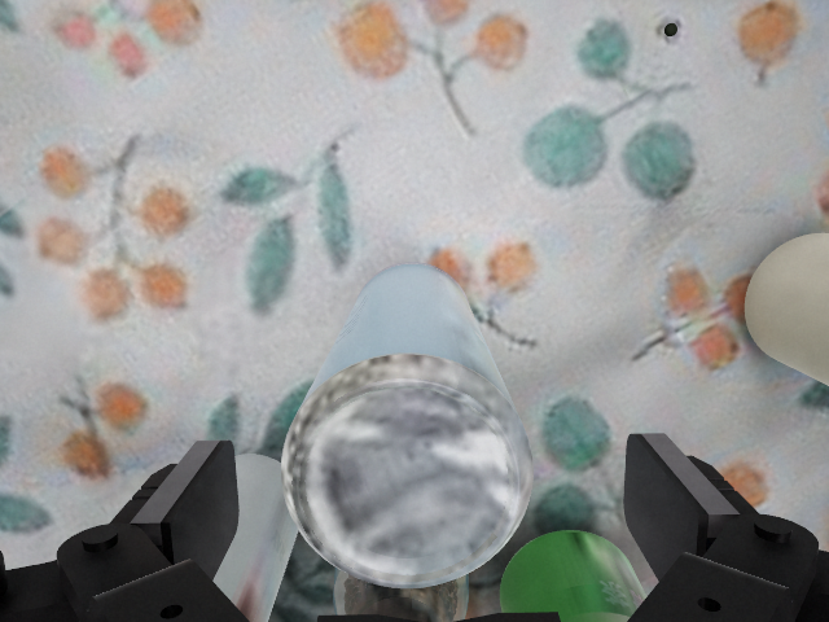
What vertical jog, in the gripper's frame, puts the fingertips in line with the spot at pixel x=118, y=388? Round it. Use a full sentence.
The up/down move of the end effector in its own frame that lines it up with the spot at pixel x=118, y=388 is 3 cm down.

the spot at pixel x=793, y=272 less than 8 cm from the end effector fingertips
No

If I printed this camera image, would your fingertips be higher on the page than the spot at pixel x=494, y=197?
No.

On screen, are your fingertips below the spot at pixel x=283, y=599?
No.

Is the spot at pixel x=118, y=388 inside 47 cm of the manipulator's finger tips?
Yes

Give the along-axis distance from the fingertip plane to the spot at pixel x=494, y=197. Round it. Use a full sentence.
Looking down the gripper's axis, the fingertips are behind the spot at pixel x=494, y=197 by 14 cm.

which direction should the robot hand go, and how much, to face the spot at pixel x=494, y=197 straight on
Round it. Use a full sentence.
Aligning the claw with the spot at pixel x=494, y=197 in the gripper's frame takes 3 cm to the right and 5 cm up.

